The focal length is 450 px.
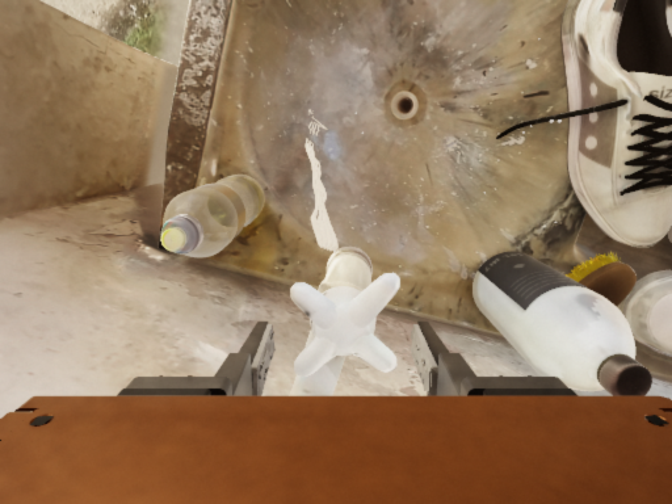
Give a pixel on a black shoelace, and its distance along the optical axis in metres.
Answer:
(571, 113), 0.500 metres

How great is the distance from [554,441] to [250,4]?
0.527 meters

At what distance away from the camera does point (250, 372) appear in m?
0.149

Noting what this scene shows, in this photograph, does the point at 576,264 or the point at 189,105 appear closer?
the point at 189,105

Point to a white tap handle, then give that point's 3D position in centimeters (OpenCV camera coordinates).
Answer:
(340, 309), at (0.2, 2.5, 19.2)

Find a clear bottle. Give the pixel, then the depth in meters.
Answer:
(229,215), 0.356 meters

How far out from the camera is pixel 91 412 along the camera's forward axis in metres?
0.101

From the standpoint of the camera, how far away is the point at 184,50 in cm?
48.4

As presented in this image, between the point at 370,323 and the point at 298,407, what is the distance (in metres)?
0.097

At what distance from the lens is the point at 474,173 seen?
65.7 centimetres

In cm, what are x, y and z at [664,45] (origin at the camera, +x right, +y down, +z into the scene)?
(34.2, -21.5, 46.5)

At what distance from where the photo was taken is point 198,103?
49.5 cm

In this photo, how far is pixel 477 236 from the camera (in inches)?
23.97

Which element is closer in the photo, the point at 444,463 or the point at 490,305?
the point at 444,463

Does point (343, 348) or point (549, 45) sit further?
point (549, 45)

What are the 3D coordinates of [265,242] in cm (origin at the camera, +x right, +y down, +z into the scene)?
(-8.7, -1.2, 55.5)

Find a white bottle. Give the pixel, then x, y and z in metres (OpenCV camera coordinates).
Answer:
[567, 351], at (0.195, 0.083, 0.375)

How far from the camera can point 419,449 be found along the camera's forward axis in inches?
3.50

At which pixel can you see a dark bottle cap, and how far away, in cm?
(639, 381), 33.7 cm

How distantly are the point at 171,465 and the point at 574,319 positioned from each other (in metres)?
0.378

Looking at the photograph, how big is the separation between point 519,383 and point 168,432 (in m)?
0.088

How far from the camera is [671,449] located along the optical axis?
0.089m
